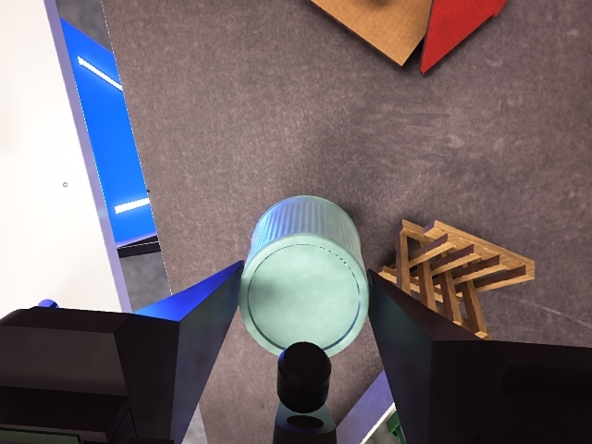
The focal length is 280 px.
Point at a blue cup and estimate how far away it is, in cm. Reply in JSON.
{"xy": [304, 296], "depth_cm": 11.7}
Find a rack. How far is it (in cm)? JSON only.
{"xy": [435, 236], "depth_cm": 20.8}
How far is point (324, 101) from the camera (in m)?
0.262
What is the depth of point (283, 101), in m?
0.263
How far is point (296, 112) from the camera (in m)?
0.264
